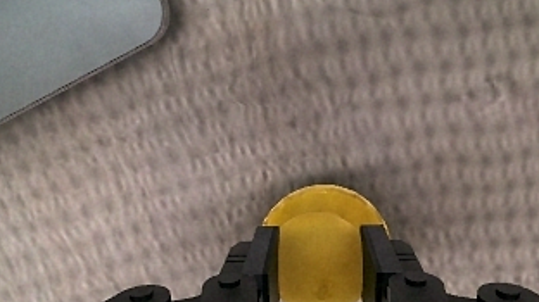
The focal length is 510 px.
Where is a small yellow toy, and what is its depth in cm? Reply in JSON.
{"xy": [317, 270], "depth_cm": 14.2}
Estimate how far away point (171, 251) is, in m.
0.199
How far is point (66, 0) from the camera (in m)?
0.157
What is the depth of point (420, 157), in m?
0.186
